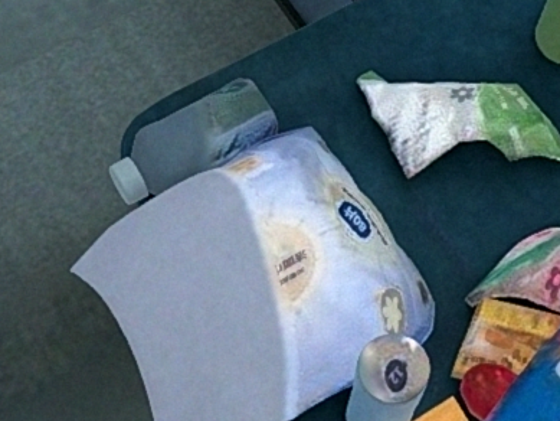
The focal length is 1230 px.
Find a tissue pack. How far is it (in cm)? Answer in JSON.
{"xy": [262, 237], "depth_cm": 97.4}
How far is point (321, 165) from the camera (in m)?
1.024
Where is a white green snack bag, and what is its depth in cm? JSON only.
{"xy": [421, 133], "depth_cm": 107.7}
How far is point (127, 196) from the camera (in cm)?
102.8
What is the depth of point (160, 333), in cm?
95.1
